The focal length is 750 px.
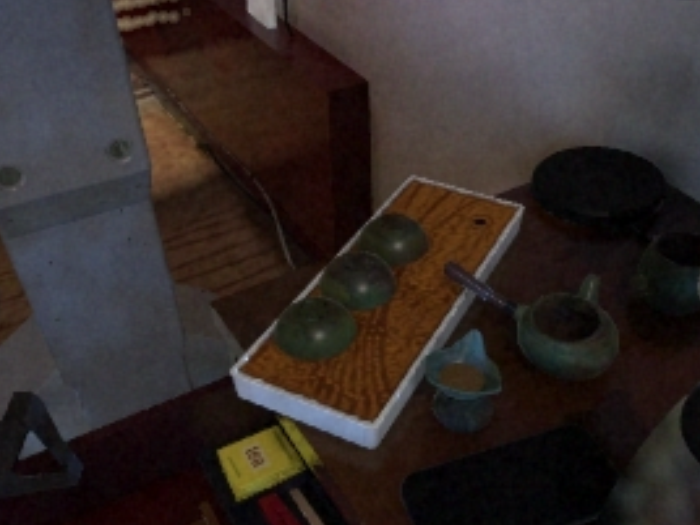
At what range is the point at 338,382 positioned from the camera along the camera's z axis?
26.77 inches

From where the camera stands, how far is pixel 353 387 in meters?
0.674

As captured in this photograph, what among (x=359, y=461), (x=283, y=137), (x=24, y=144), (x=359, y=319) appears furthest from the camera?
(x=283, y=137)

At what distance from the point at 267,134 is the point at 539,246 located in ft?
4.024

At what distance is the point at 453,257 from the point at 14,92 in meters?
0.484

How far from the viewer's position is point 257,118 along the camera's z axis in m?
2.018

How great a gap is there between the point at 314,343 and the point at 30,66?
16.22 inches

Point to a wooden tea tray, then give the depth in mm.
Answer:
(319, 387), 676 mm

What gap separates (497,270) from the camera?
0.847 m

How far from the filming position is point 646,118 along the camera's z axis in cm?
98.3

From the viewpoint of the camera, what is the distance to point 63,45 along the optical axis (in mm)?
815

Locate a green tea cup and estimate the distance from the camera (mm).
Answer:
(403,244), 810 mm

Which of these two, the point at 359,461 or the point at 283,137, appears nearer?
the point at 359,461

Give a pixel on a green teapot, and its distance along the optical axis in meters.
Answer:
(583, 346), 0.668 meters

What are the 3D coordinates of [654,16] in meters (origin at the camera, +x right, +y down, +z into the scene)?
(0.377, -0.300, 0.925)

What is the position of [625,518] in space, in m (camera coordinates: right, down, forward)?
(0.174, 0.162, 0.450)

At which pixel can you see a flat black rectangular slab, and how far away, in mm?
(505, 487), 589 mm

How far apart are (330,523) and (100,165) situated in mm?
482

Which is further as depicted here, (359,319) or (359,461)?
(359,319)

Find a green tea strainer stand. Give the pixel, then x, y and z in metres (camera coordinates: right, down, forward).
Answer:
(455, 380), at (0.096, 0.106, 0.656)

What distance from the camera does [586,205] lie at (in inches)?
35.63

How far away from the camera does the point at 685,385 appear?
0.696m
